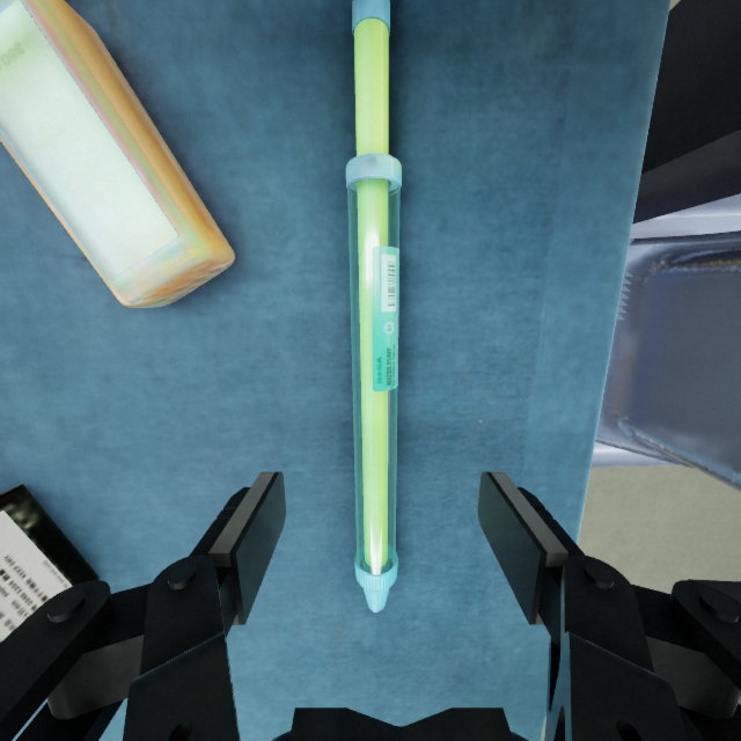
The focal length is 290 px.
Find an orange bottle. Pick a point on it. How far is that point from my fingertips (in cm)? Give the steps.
Where the fingertips would meet: at (382, 492), depth ≈ 11.0 cm
Orange bottle: at (105, 184), depth ≈ 13.6 cm
Ahead = object depth − fingertip depth = 13.6 − 11.0 = 2.6 cm
Right of the fingertips ≈ -12.7 cm
Down from the fingertips ≈ -13.1 cm
Straight-line distance = √(ahead² + right² + down²) = √(2.6² + (-12.7)² + (-13.1)²) = 18.4 cm
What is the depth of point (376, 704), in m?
0.277
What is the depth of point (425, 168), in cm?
17.1
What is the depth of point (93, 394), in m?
0.205
